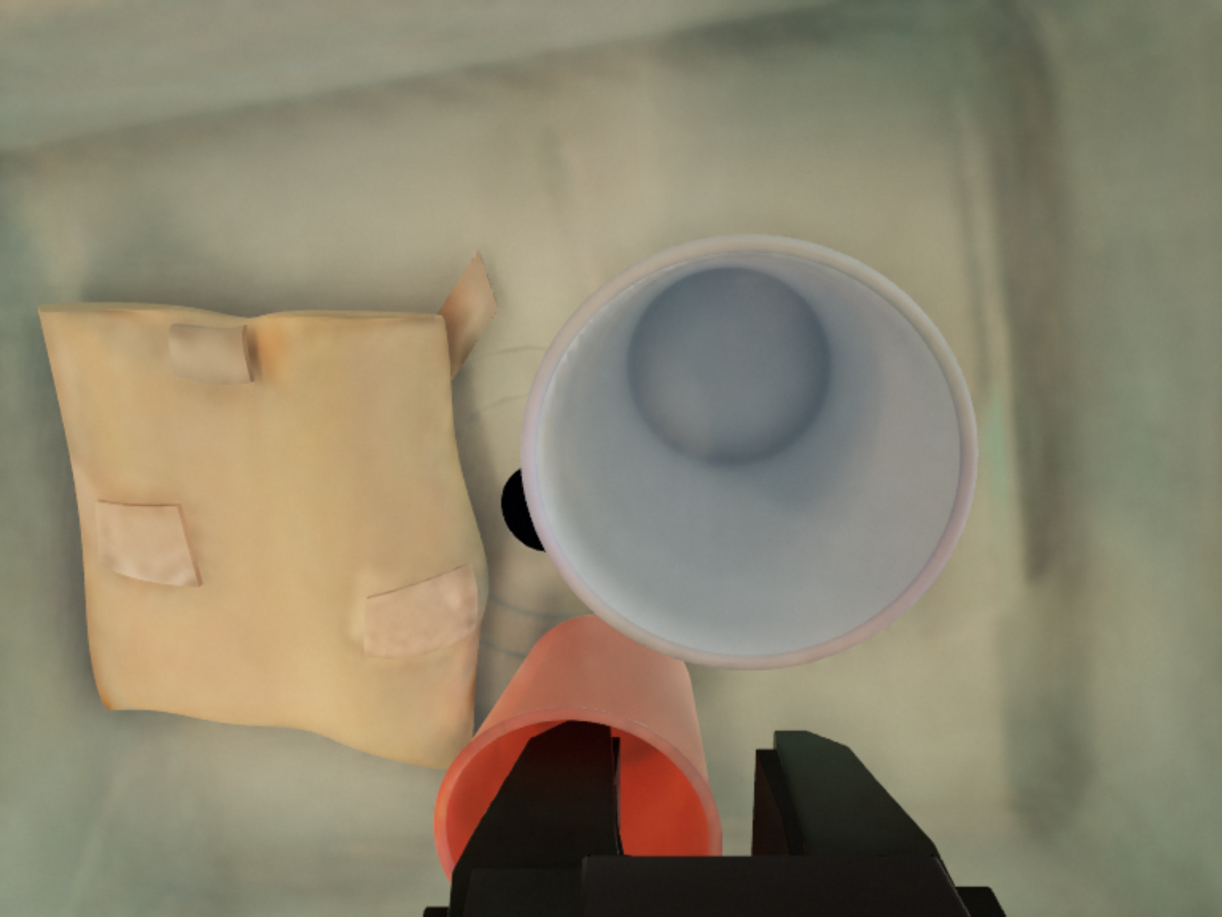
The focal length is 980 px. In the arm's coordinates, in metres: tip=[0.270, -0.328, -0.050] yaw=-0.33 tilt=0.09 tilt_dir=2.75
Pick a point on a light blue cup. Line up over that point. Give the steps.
Light blue cup: at (704, 406)
Where the gripper would land: (687, 701)
Offset right in the picture ≈ 0.001 m
Offset up in the picture ≈ 0.054 m
Picture right, in the arm's axes = (cos(yaw), sin(yaw)) = (cos(-0.33), sin(-0.33)) = (0.946, -0.324)
Picture up, in the arm's axes = (-sin(yaw), cos(yaw)) = (0.324, 0.946)
Move = offset right * picture right + offset up * picture up = 0.001 * (0.946, -0.324) + 0.054 * (0.324, 0.946) = (0.018, 0.051) m
Target = tip + move = (0.270, -0.328) + (0.018, 0.051) = (0.288, -0.277) m
Length of the move = sqrt(0.018^2 + 0.051^2) = 0.054 m
Lined up to begin with (within 0.02 m)? 0.054 >= 0.02, so no
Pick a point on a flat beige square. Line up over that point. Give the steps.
Flat beige square: at (280, 580)
Where the gripper would land: (687, 701)
Offset right in the picture ≈ -0.073 m
Offset up in the picture ≈ 0.025 m
Picture right, in the arm's axes = (cos(yaw), sin(yaw)) = (cos(-0.33), sin(-0.33)) = (0.946, -0.324)
Picture up, in the arm's axes = (-sin(yaw), cos(yaw)) = (0.324, 0.946)
Move = offset right * picture right + offset up * picture up = -0.073 * (0.946, -0.324) + 0.025 * (0.324, 0.946) = (-0.061, 0.047) m
Target = tip + move = (0.270, -0.328) + (-0.061, 0.047) = (0.209, -0.281) m
Length of the move = sqrt((-0.061)^2 + 0.047^2) = 0.077 m
Lined up to begin with (within 0.02 m)? 0.077 >= 0.02, so no
